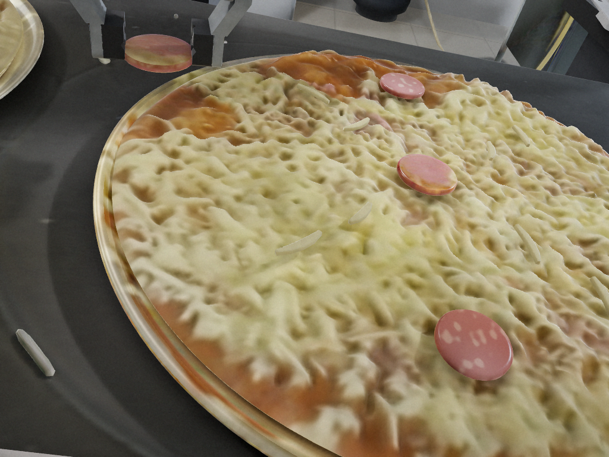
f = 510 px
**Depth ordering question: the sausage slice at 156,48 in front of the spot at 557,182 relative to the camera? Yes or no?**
yes

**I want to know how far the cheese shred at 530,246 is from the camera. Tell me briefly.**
Somewhere near 25.1 centimeters.

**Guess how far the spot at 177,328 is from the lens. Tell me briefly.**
Maybe 18.8 centimeters.

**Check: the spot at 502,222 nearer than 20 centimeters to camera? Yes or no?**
no

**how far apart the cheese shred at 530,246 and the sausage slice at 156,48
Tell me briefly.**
Roughly 20.7 centimeters.

